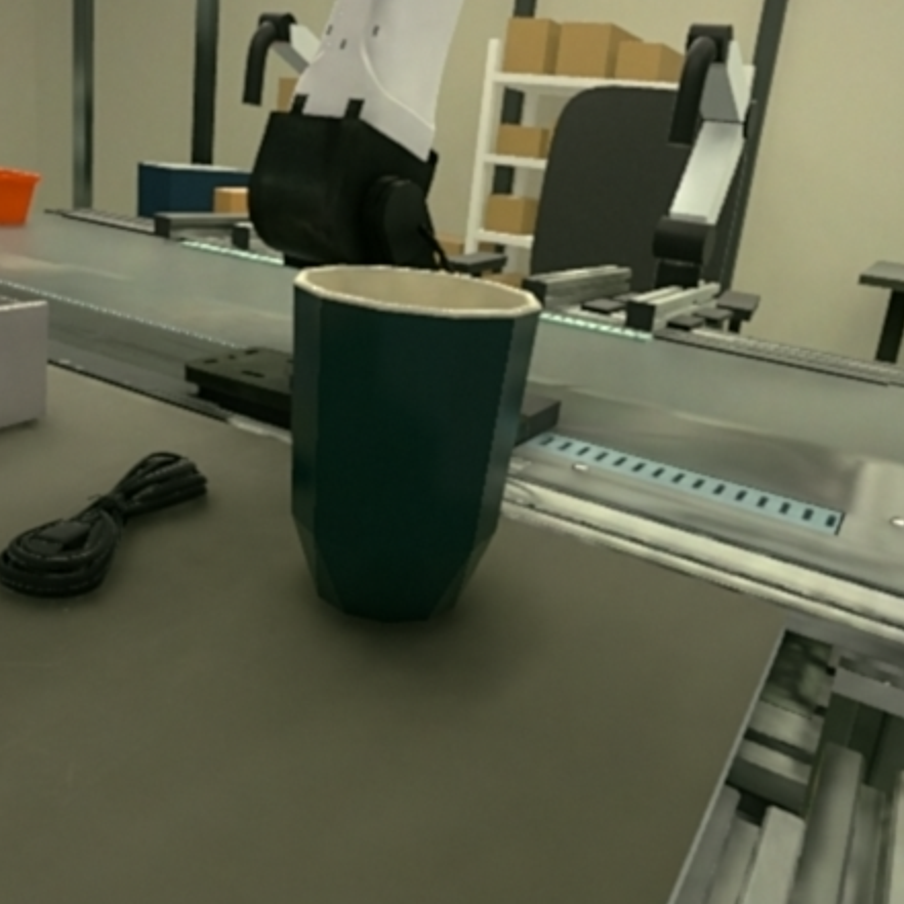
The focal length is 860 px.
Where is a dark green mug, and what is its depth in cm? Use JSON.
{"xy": [365, 382], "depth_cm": 26.2}
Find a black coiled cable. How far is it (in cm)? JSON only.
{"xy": [103, 513], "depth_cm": 32.9}
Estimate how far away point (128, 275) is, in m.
0.875
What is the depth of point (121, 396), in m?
0.503
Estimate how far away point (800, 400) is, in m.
0.670
